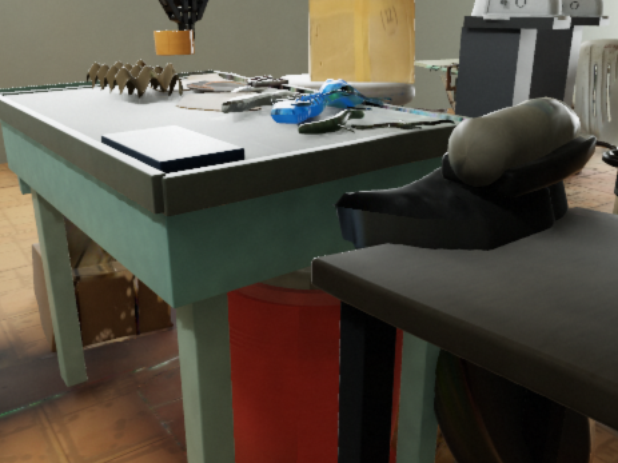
- depth of the egg tray at (166, 79): 112 centimeters.
- farther target (pixel (603, 128), the orange tape roll at (171, 42)): Pixel (603, 128).
- estimated depth of the crumpled blue plastic bag at (337, 91): 95 centimeters.
- pixel (373, 59) vs pixel (481, 55) farther: Pixel (373, 59).
- depth gap pixel (234, 348) vs pixel (495, 200): 35 centimeters.
- depth of pixel (350, 32): 179 centimeters.
- pixel (108, 276) camera depth: 161 centimeters.
